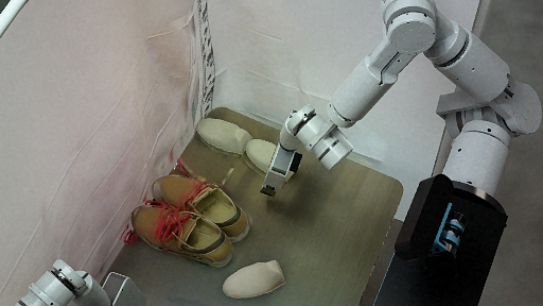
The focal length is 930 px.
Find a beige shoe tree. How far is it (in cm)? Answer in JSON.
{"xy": [220, 138], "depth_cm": 240.6}
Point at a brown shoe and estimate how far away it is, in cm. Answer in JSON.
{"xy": [212, 252], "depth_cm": 220.3}
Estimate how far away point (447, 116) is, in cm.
194.8
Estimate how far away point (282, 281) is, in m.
2.224
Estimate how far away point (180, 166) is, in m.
2.399
